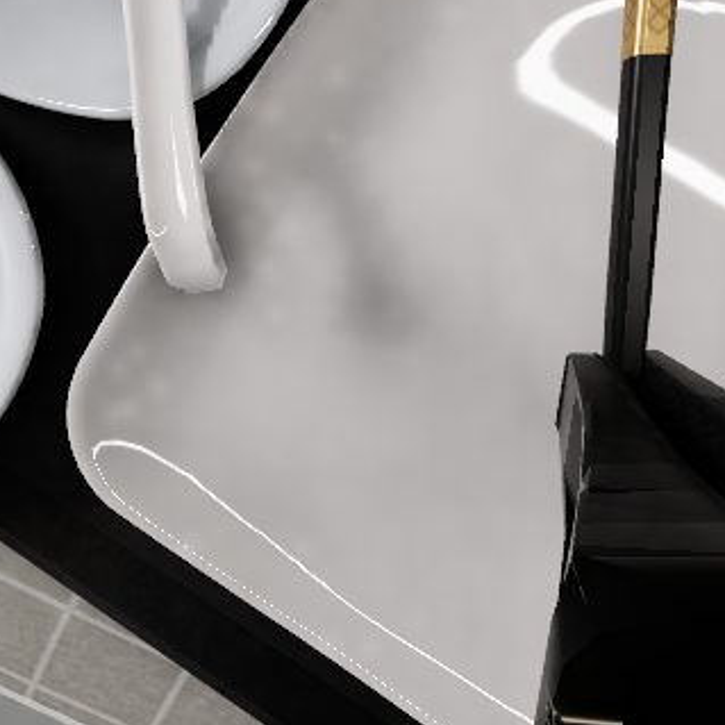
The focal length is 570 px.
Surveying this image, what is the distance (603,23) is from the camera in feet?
0.436

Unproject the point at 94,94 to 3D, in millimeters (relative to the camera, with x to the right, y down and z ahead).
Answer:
(-61, -62, 129)

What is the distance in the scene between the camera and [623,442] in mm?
82

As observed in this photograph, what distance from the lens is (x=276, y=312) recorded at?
0.163m

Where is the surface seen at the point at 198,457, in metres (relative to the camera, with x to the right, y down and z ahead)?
(-0.048, 0.027, 0.173)

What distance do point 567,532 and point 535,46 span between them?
0.114 metres

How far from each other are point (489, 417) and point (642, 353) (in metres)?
0.065

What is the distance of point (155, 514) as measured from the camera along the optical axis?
16.8 cm

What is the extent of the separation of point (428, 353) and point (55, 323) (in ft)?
0.374

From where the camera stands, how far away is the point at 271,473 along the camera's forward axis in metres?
0.178

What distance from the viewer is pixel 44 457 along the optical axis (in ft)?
0.631

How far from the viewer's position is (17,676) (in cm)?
22.8

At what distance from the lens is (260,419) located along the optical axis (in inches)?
6.81

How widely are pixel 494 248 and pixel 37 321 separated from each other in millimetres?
119

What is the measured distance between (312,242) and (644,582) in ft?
0.409

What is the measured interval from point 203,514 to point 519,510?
95 mm

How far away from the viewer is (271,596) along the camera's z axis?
17.9 cm

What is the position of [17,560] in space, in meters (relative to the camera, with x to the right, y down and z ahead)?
(-0.122, 0.069, 0.212)
